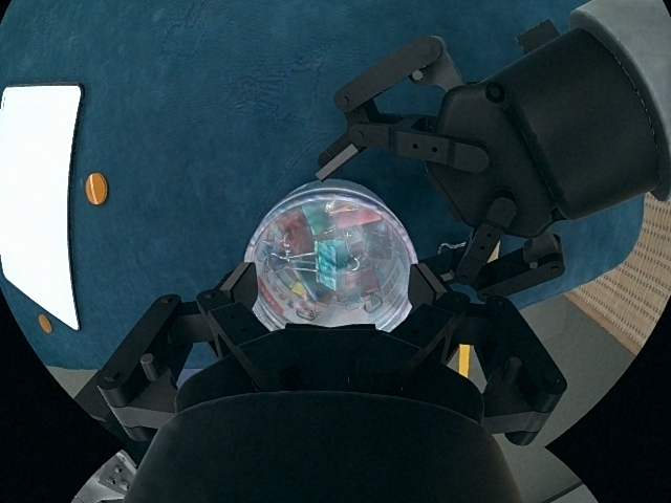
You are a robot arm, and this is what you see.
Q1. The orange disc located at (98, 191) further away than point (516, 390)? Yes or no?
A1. Yes.

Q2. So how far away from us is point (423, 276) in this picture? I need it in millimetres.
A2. 132

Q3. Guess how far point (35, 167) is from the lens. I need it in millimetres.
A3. 192

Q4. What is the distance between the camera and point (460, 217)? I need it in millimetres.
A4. 137

